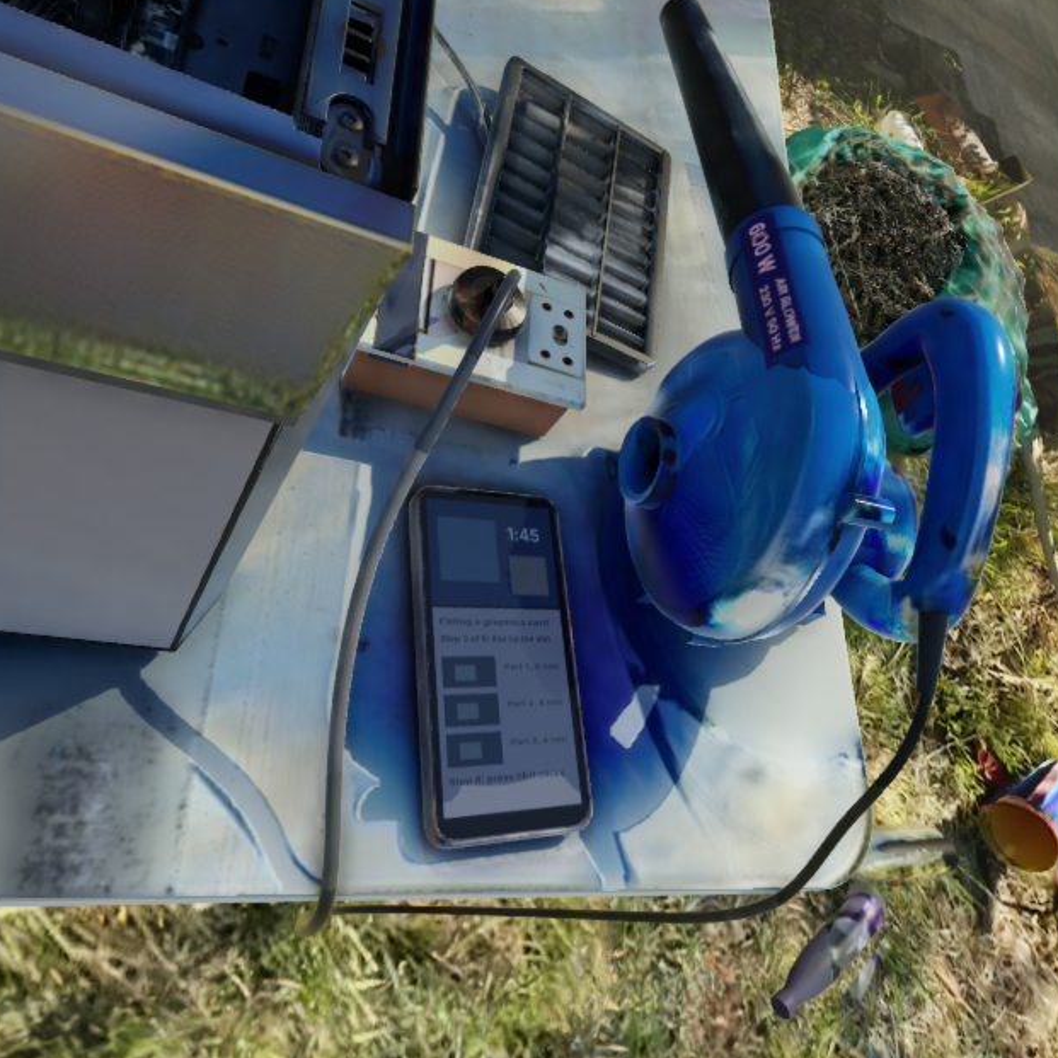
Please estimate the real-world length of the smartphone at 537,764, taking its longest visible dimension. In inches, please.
6.3

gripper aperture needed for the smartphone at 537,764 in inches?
3.0

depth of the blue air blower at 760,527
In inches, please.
14.3

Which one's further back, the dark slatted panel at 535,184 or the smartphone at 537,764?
dark slatted panel

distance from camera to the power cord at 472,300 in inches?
16.1

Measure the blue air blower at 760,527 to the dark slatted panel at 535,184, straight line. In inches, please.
11.2

